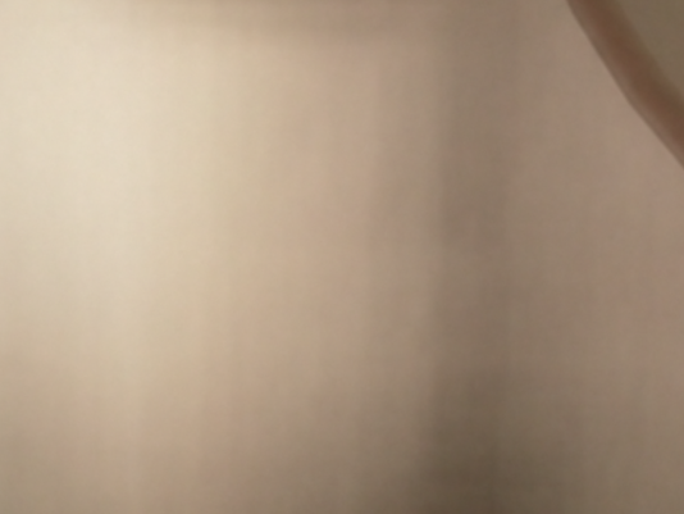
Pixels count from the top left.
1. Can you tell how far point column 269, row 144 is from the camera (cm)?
7.2
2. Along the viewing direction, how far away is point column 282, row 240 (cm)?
7.3
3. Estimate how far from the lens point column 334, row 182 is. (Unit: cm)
7.3
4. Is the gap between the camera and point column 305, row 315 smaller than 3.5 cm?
No
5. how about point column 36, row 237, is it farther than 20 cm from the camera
No
